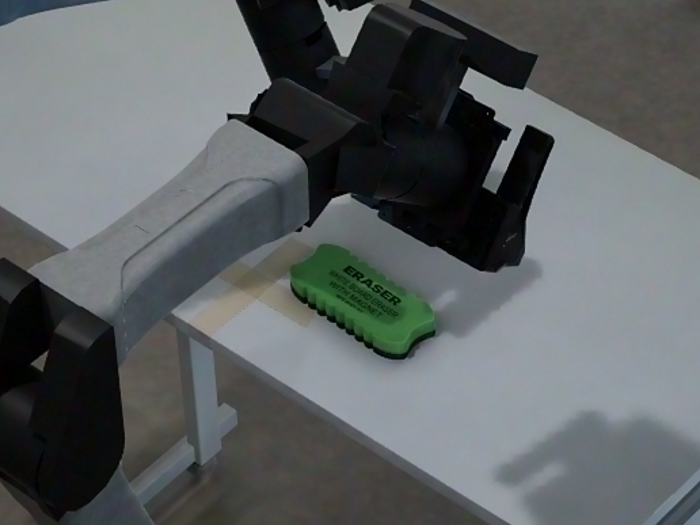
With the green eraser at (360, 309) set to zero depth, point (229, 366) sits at 1.01 meters.
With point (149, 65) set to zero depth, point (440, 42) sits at -0.74 meters.
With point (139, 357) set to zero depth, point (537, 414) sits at -1.08 meters.
